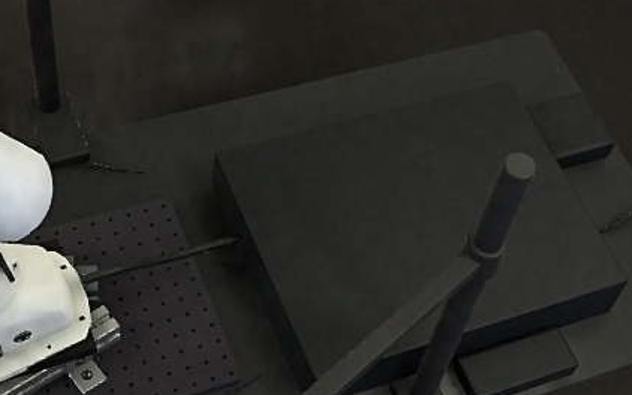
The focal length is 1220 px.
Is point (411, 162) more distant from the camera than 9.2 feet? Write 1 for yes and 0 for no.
0

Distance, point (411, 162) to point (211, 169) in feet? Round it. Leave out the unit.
1

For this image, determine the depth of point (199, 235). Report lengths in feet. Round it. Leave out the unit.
6

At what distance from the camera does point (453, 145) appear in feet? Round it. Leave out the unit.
6

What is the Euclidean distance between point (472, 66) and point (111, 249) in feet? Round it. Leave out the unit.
2

